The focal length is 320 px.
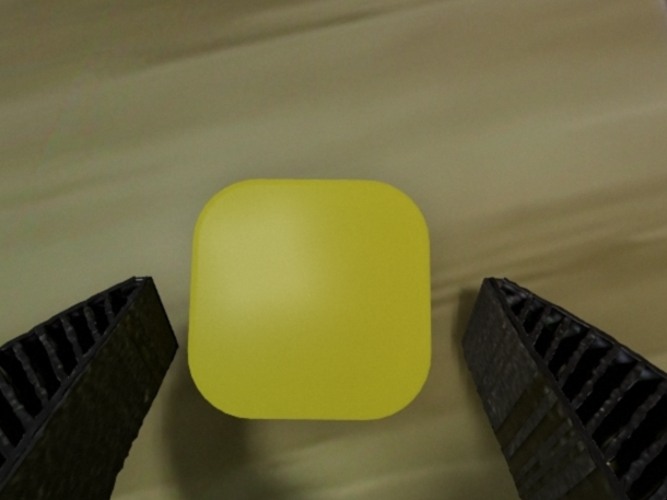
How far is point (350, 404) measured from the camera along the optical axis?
0.235 ft

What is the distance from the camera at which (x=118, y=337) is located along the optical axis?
6.3cm

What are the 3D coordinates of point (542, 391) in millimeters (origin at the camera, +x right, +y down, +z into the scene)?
(35, 24, 55)

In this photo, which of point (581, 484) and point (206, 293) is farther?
point (206, 293)

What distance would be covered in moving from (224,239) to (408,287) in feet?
0.144

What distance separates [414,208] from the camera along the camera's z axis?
2.99 inches

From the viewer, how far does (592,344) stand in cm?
6.3

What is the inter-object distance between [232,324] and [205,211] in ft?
0.088

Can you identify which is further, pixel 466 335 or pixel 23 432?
pixel 466 335

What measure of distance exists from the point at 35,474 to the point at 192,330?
0.106 feet

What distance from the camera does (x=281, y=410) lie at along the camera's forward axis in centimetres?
7.1

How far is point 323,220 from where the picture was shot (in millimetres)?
76

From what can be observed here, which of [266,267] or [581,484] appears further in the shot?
[266,267]

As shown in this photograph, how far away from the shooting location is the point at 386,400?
0.072 meters

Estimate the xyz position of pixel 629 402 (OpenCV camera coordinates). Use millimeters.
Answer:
(55, 28, 60)

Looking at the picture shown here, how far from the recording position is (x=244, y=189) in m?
0.076

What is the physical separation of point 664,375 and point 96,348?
9.8cm

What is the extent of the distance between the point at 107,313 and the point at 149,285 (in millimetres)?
11

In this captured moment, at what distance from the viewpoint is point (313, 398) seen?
7.2 cm

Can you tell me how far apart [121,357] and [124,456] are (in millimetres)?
21

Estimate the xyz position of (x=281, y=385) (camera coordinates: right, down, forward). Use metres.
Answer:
(-0.012, 0.030, 0.072)
